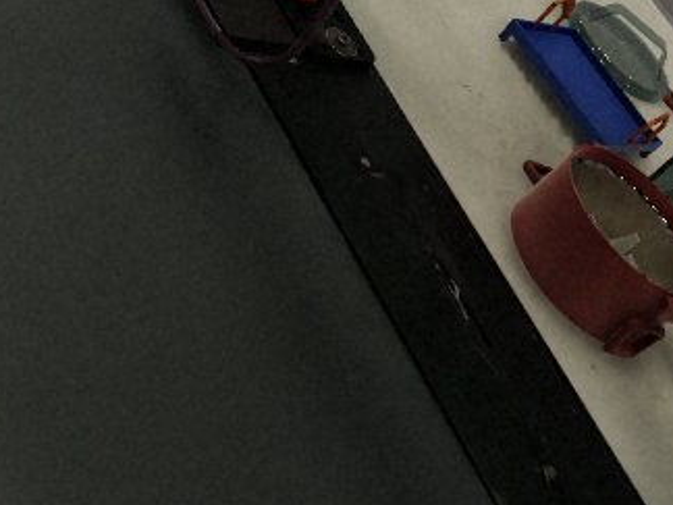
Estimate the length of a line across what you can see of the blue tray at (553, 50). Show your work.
Real span ≈ 17.6 cm
Edges: (538, 16), (656, 151)
Span in the image = √((656 - 538)² + (151 - 16)²) = 179 px
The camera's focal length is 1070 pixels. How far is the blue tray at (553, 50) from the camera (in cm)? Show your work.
Distance = focal length · real span / span in the image = 1070 · 17.6 / 179 = 105.2 cm
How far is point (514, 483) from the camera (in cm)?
61.9
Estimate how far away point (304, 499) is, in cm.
51.3
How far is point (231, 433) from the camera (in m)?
0.510
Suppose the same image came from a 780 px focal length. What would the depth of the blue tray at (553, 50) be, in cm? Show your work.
Distance = focal length · real span / span in the image = 780 · 17.6 / 179 = 76.7 cm
